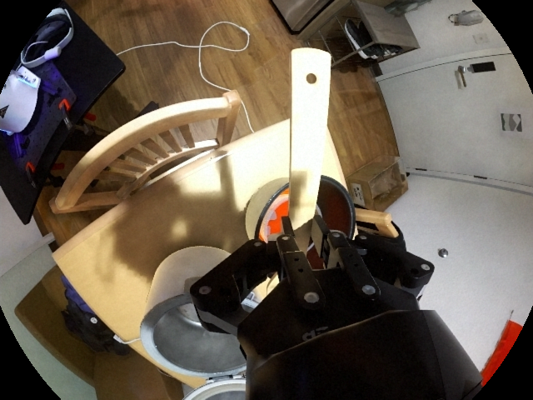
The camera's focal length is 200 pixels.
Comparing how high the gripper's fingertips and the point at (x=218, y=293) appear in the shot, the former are higher.
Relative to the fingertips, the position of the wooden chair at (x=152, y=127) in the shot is higher.
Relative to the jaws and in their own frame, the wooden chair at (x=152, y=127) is 232 millimeters left, 106 millimeters up and 173 millimeters forward.
